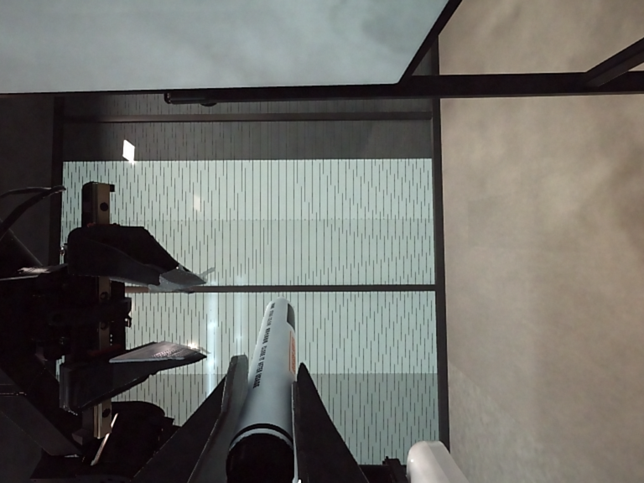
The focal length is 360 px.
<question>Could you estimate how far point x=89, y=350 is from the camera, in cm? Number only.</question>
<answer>23.4</answer>
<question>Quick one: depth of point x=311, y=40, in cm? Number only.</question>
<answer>53.6</answer>
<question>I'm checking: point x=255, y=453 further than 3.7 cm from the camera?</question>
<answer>Yes.</answer>
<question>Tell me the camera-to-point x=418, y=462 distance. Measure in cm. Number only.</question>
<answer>48.2</answer>
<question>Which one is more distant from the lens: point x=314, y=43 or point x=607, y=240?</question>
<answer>point x=607, y=240</answer>
